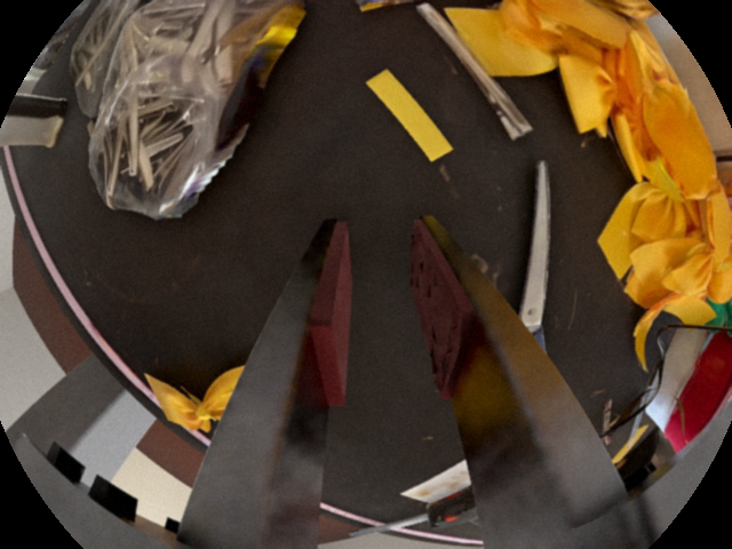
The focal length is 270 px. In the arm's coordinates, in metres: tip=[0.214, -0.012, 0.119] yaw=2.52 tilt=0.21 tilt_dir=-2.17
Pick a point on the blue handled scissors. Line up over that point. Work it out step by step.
Blue handled scissors: pixel (539, 260)
Going straight down, the gripper lands at: (376, 236)
Error right in the picture ≈ 0.073 m
Error up in the picture ≈ -0.009 m
Picture right, in the arm's axes = (cos(yaw), sin(yaw)) = (cos(2.52), sin(2.52)) = (-0.813, 0.582)
Picture up, in the arm's axes = (-sin(yaw), cos(yaw)) = (-0.582, -0.813)
Move = error right × picture right + error up × picture up = 0.073 × (-0.813, 0.582) + (-0.009) × (-0.582, -0.813) = (-0.054, 0.050) m
Goal = tip + move = (0.214, -0.012) + (-0.054, 0.050) = (0.160, 0.038) m
Distance to move = √((-0.054)² + 0.050²) = 0.074 m
Already lined up (within 0.02 m)? 0.074 ≥ 0.02, so no
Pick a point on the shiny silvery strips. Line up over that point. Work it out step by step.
Shiny silvery strips: pixel (510, 116)
Going straight down, the gripper lands at: (376, 236)
Error right in the picture ≈ 0.057 m
Error up in the picture ≈ 0.052 m
Picture right, in the arm's axes = (cos(yaw), sin(yaw)) = (cos(2.52), sin(2.52)) = (-0.813, 0.582)
Picture up, in the arm's axes = (-sin(yaw), cos(yaw)) = (-0.582, -0.813)
Move = error right × picture right + error up × picture up = 0.057 × (-0.813, 0.582) + 0.052 × (-0.582, -0.813) = (-0.077, -0.009) m
Goal = tip + move = (0.214, -0.012) + (-0.077, -0.009) = (0.137, -0.021) m
Distance to move = √((-0.077)² + (-0.009)²) = 0.078 m
Already lined up (within 0.02 m)? 0.078 ≥ 0.02, so no
